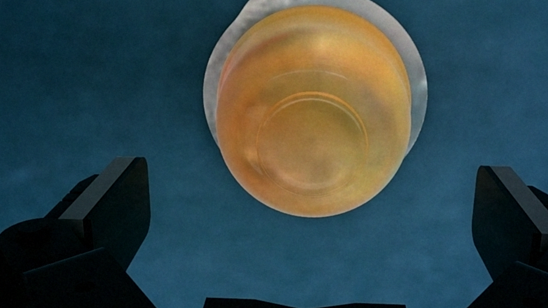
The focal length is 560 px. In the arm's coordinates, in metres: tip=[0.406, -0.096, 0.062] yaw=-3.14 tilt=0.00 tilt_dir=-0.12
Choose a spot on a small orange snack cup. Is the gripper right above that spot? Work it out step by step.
Small orange snack cup: at (314, 82)
Going straight down, the gripper lands at: (310, 149)
Gap right in the image ≈ 0.001 m
Gap up in the image ≈ 0.021 m
Image right, in the arm's axes = (cos(yaw), sin(yaw)) = (cos(-3.14), sin(-3.14)) = (-1.000, -0.002)
Image up, in the arm's axes = (-sin(yaw), cos(yaw)) = (0.002, -1.000)
Move = gap right · image right + gap up · image up = 0.001 · (-1.000, -0.002) + 0.021 · (0.002, -1.000) = (-0.001, -0.021) m
Goal = tip + move = (0.406, -0.096) + (-0.001, -0.021) = (0.405, -0.117) m
Length of the move = √((-0.001)² + (-0.021)²) = 0.021 m
Lined up (within 0.02 m)? 0.021 ≥ 0.02, so no
